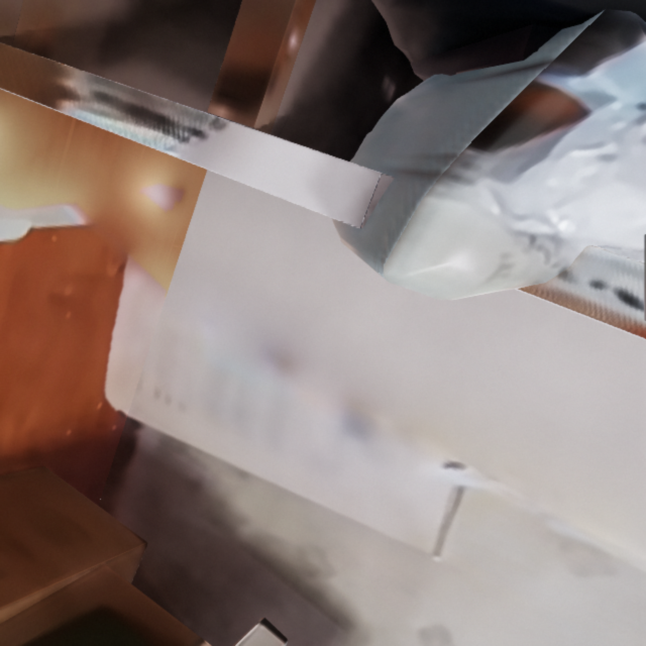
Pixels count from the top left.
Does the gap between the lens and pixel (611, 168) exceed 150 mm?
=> yes
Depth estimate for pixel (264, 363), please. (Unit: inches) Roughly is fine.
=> I'd estimate 43 in.
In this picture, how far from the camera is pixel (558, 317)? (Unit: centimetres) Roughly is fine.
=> I'd estimate 89 cm.
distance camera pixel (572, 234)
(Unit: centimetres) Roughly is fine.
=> Roughly 38 cm from the viewpoint.
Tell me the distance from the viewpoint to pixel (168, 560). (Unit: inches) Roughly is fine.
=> 48 in, roughly.
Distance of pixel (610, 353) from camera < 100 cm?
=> yes
